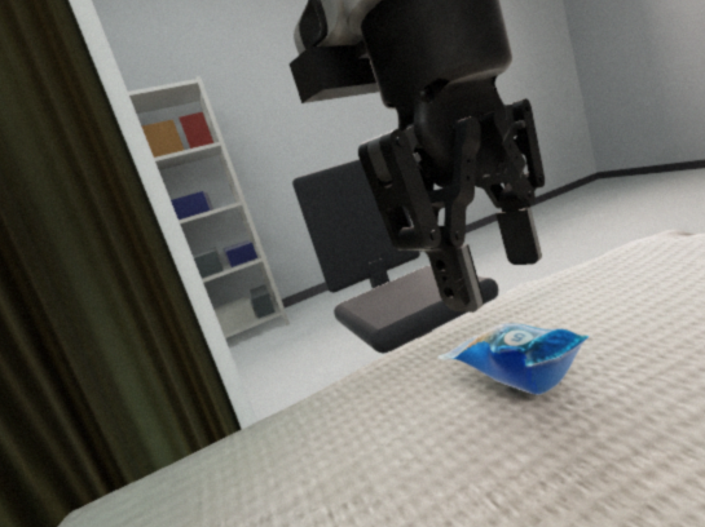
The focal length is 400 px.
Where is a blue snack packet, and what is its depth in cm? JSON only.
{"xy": [512, 361], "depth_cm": 23.5}
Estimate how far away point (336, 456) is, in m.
0.248
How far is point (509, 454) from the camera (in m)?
0.210
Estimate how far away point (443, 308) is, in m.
1.139
